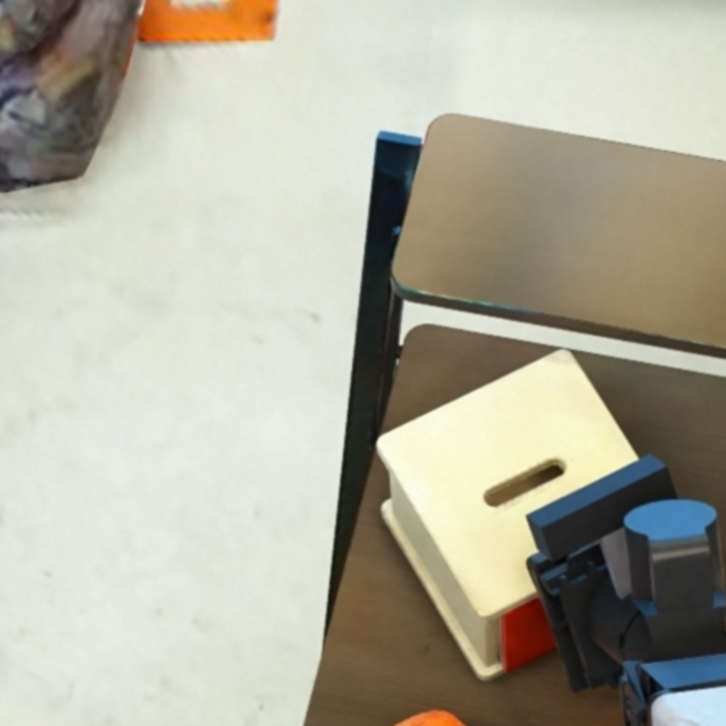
Is the spot at (29, 213) out past 6.3 metres from the camera?
Answer: no
Q: distance between the spot at (435, 699) and the spot at (457, 492)?
Answer: about 0.15 metres
Give the depth of the spot at (210, 463) relative to the camera.
Answer: about 3.29 metres
